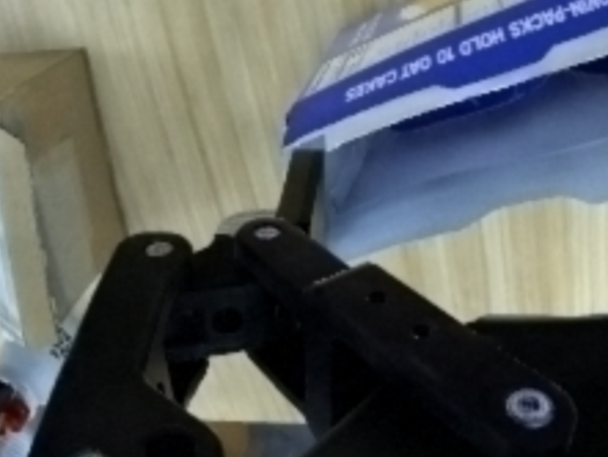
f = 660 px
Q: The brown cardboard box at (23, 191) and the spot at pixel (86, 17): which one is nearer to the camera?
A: brown cardboard box at (23, 191)
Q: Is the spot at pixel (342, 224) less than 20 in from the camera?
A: yes
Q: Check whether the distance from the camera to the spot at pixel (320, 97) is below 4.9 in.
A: no
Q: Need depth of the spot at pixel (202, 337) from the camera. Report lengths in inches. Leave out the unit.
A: 5
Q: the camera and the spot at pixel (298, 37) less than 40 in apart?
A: yes
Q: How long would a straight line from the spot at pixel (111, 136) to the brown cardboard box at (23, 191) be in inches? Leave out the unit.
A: 5
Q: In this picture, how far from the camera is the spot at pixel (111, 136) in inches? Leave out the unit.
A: 19
